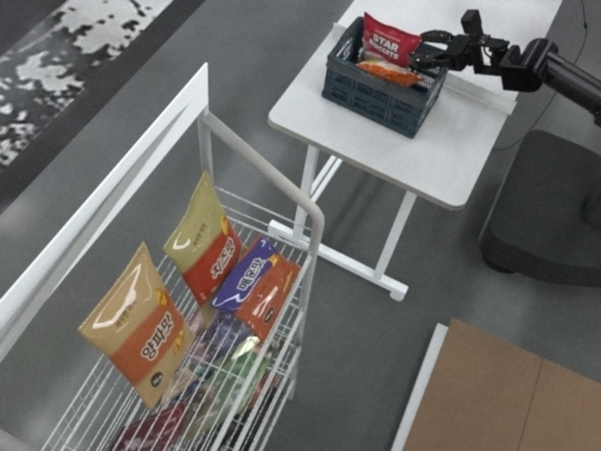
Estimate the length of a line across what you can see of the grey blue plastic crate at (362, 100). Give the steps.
Actual size ≈ 33.5 cm
Opposite edges: (331, 50), (431, 110)
Size in the image = √((431 - 331)² + (110 - 50)²) = 117 px
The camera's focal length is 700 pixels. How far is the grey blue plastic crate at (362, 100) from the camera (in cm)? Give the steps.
Depth = focal length × actual size / size in the image = 700 × 33.5 / 117 = 200.4 cm
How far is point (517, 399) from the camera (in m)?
2.297
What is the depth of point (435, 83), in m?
1.888
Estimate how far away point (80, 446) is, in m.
2.165
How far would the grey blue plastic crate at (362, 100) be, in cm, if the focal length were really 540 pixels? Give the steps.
Depth = focal length × actual size / size in the image = 540 × 33.5 / 117 = 154.6 cm
